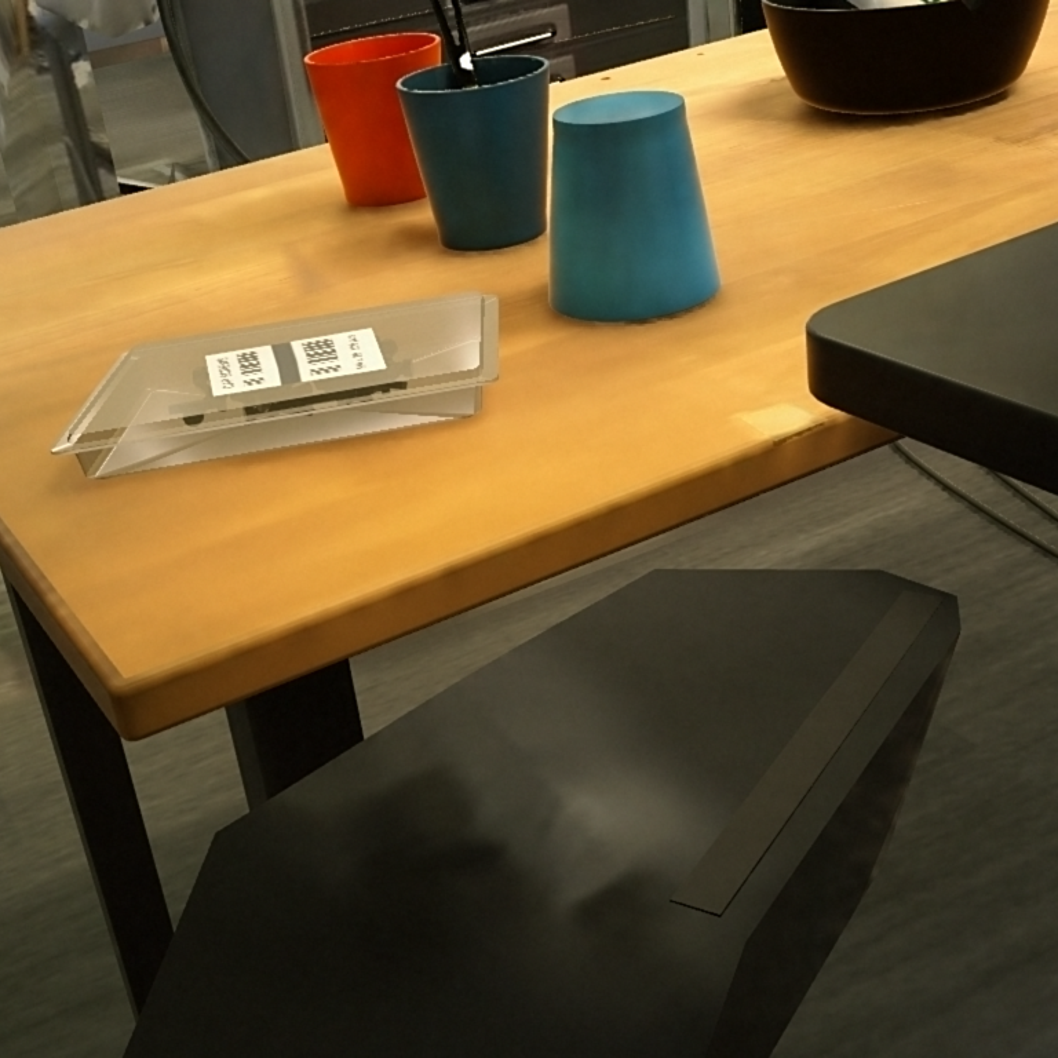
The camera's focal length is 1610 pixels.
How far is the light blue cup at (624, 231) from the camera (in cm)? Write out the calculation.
Real size ≈ 10.2 cm
Opposite edges: (602, 95), (639, 319)
Size in pixels = sqrt((639 - 602)^2 + (319 - 95)^2) = 227 px
Distance from the camera = focal length * real size / size in pixels = 1610 * 10.2 / 227 = 72.3 cm
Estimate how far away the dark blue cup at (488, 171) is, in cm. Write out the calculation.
Real size ≈ 8.3 cm
Opposite edges: (474, 88), (501, 249)
Size in pixels = sqrt((501 - 474)^2 + (249 - 88)^2) = 163 px
Distance from the camera = focal length * real size / size in pixels = 1610 * 8.3 / 163 = 82.0 cm
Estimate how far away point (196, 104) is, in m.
2.175
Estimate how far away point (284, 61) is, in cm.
218.8
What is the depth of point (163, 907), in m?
1.127
